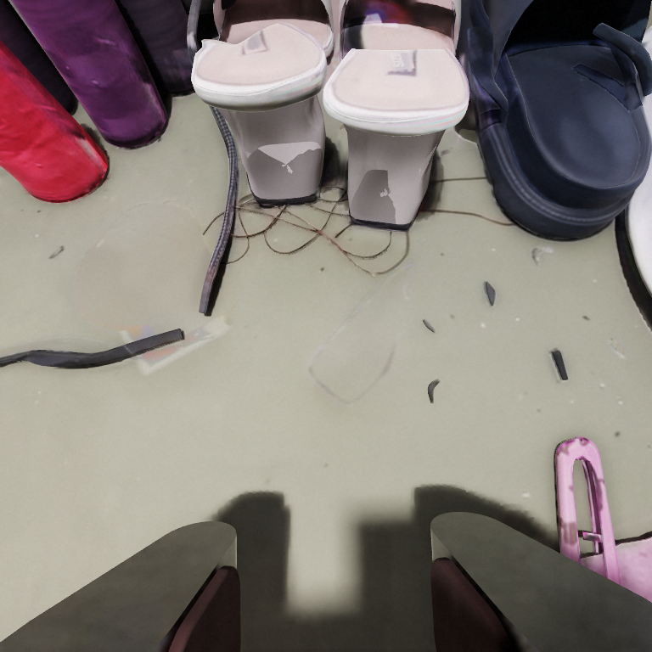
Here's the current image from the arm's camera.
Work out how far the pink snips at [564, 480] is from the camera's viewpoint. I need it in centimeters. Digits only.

14.1

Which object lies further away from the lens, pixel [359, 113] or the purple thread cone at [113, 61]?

purple thread cone at [113, 61]

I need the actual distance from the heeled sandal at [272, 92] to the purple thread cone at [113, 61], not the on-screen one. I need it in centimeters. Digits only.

11.8

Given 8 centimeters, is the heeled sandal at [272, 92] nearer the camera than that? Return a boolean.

false

